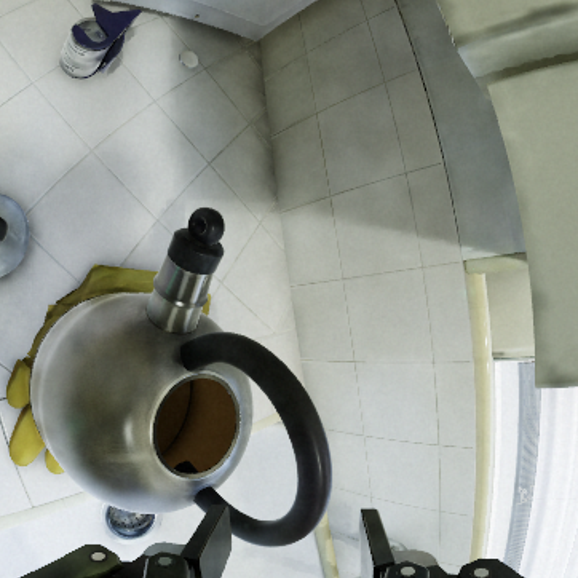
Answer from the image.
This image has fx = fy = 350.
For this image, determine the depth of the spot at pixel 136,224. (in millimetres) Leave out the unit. 343
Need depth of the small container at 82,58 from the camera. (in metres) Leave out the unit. 0.255
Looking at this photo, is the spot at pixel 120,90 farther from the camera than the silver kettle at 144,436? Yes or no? yes
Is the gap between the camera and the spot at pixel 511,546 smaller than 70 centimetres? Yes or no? yes
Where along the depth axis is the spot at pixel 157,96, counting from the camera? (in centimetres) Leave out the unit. 36.2
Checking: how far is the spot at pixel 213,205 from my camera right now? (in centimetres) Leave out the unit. 41.8
